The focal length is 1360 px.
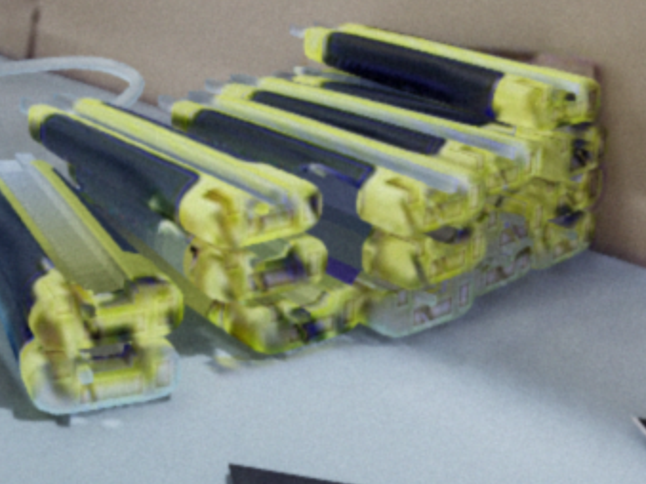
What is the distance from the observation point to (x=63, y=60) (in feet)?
1.895

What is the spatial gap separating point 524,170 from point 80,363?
16.6 cm

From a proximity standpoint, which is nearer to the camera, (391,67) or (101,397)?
(101,397)

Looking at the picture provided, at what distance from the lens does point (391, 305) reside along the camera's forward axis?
39.6 centimetres

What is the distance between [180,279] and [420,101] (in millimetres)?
119

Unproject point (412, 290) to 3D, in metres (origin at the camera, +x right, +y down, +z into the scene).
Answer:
(0.026, 0.014, 0.400)

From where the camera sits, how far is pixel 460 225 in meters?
0.406

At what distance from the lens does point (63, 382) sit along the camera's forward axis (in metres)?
0.350

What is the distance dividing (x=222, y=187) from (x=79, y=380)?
68 millimetres

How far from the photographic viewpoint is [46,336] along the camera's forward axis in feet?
1.142

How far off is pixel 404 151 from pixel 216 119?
0.070m

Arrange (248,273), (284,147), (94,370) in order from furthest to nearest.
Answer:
(284,147), (248,273), (94,370)

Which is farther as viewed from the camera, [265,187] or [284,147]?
[284,147]

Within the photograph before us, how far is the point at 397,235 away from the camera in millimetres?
396

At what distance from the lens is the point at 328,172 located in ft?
1.345

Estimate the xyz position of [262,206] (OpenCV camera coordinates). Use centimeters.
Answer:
(-1.6, -1.0, 37.2)

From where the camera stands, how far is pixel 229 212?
0.376m
